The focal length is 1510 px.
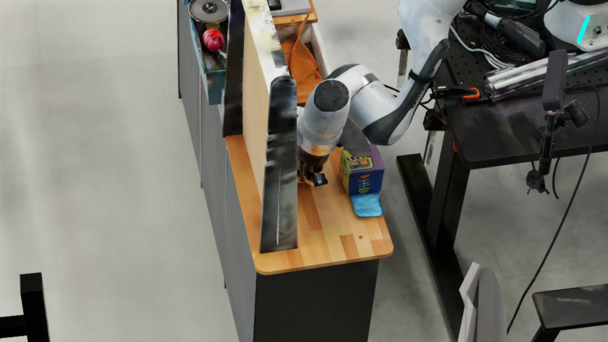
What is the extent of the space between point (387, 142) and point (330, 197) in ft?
0.990

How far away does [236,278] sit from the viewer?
139.81 inches

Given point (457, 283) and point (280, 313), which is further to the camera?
point (457, 283)

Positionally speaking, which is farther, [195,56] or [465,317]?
[195,56]

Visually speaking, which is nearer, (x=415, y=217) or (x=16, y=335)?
(x=16, y=335)

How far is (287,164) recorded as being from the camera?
9.710 ft

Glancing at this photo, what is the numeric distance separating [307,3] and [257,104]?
655 millimetres

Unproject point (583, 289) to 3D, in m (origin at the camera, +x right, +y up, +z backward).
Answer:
(0.545, -0.230, -2.936)

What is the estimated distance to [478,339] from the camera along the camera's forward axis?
8.633 feet

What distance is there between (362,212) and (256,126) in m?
0.312

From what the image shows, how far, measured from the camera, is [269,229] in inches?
122.26

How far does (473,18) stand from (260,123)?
66.5 cm

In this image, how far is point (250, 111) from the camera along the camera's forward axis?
10.458 ft

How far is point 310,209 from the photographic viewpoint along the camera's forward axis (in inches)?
127.93

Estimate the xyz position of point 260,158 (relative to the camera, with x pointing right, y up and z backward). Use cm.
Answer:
(-9.1, 2.7, -313.5)

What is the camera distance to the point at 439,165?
3.726 m

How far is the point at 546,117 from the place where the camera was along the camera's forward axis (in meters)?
3.166
